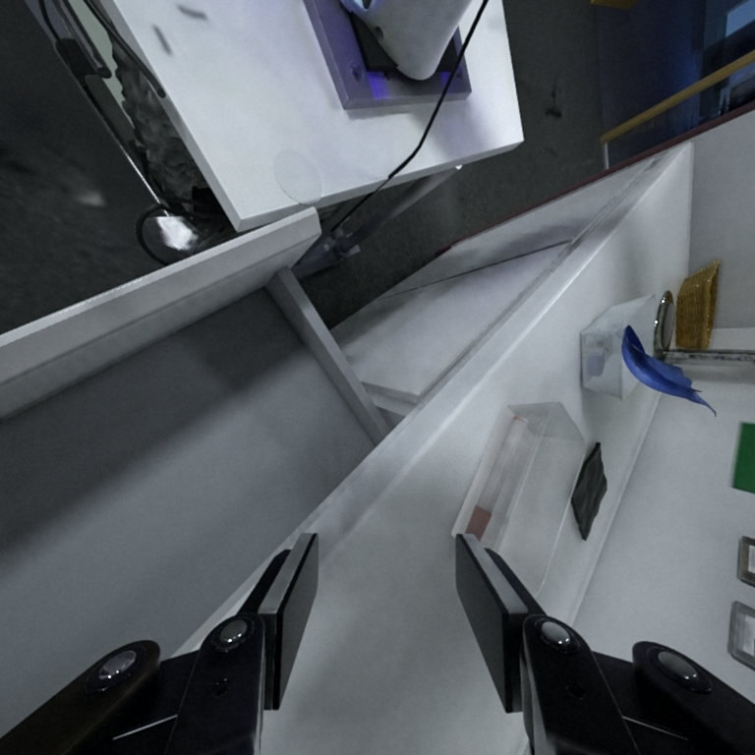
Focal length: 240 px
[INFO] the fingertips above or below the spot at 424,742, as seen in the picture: Above.
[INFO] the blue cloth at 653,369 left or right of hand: Right.
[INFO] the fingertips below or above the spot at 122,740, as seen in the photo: Above.
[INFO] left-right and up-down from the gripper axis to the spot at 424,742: Right: 42mm, down: 275mm.
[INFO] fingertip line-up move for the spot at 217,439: Left: 190mm, up: 13mm.
